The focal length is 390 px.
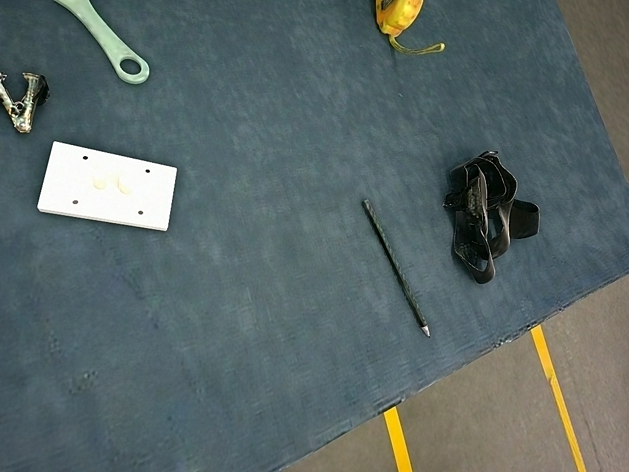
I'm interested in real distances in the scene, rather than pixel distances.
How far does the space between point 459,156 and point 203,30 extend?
1.210 ft

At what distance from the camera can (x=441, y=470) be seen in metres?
1.31

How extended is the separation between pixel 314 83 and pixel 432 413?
49.22 inches

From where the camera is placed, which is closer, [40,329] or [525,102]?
[40,329]

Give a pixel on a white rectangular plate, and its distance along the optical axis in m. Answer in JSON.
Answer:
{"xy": [78, 170], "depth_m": 0.328}

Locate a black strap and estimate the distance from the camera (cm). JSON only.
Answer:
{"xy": [494, 182], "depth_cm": 53.5}

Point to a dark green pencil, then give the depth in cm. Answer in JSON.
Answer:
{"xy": [379, 233], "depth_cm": 45.4}

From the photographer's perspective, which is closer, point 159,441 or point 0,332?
point 0,332

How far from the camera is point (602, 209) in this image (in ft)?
2.24

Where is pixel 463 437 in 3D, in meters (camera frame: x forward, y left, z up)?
(1.378, -0.527, -0.714)

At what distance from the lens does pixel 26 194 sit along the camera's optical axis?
1.039 feet

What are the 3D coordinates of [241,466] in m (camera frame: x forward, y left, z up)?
(0.343, 0.065, -0.203)

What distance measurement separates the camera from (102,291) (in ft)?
1.07

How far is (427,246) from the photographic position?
491 mm

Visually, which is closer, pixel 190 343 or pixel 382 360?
pixel 190 343

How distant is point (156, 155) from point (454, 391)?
1382 millimetres

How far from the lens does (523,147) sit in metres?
0.62

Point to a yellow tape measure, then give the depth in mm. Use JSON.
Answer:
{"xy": [400, 13], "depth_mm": 499}

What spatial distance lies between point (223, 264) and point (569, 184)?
1.965 feet

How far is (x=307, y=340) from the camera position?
0.39 metres

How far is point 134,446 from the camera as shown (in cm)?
31.2
